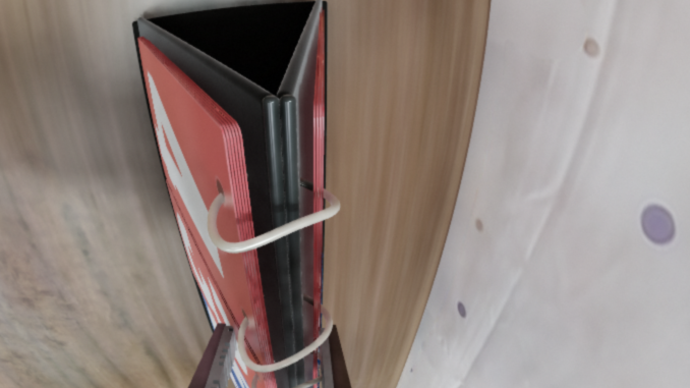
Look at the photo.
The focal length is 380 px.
Distance from the end of the fingers to point (x=84, y=43), please.
(A) 11 cm
(B) 18 cm
=> B
I'm trying to aim at point (x=381, y=99) — tell me the sideways and up/down shift.
(A) left by 7 cm, down by 10 cm
(B) right by 7 cm, up by 10 cm
(C) left by 7 cm, up by 10 cm
(D) right by 7 cm, down by 10 cm
=> B
how far do I still have to push forward to be even with point (x=381, y=99)
(A) 22 cm
(B) 13 cm
=> B
